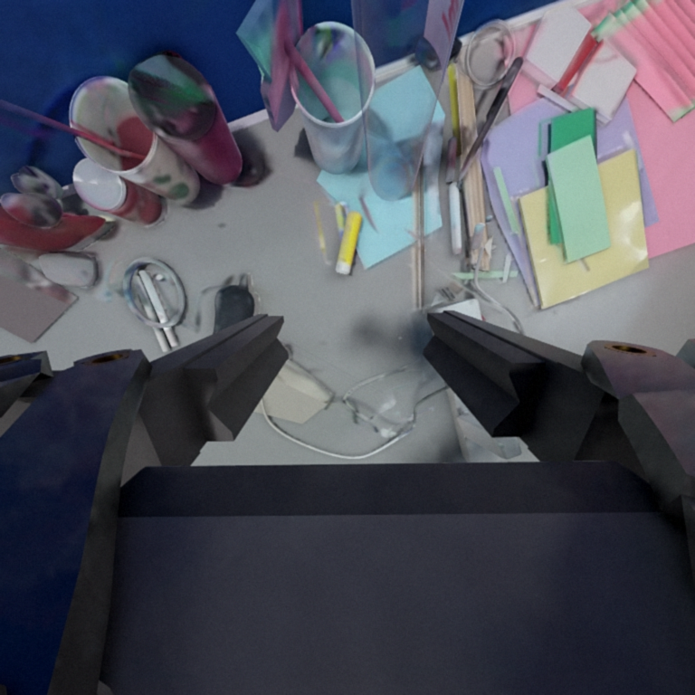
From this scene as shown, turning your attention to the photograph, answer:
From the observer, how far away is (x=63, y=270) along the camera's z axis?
10.60 inches

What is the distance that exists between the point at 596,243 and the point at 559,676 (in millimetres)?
430

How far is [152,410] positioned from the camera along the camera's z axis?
0.042 m

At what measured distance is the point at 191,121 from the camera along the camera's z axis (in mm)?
191

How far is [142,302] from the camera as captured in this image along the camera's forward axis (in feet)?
0.945

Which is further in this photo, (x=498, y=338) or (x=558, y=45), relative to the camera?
(x=558, y=45)

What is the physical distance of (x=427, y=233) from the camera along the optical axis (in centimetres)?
28.4

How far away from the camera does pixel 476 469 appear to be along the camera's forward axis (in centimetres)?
2.2

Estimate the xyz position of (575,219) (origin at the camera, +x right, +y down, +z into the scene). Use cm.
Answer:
(28.4, -15.9, 27.0)

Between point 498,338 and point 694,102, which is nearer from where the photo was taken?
point 498,338

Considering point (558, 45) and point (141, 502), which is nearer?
point (141, 502)

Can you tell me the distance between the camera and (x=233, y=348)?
0.061 m

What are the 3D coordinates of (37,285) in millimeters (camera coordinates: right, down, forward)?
(-409, -82, 287)

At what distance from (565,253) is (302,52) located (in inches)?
14.04

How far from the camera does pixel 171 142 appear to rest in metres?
0.194

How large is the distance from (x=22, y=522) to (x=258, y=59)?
0.253 meters

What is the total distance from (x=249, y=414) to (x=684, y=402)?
0.080m

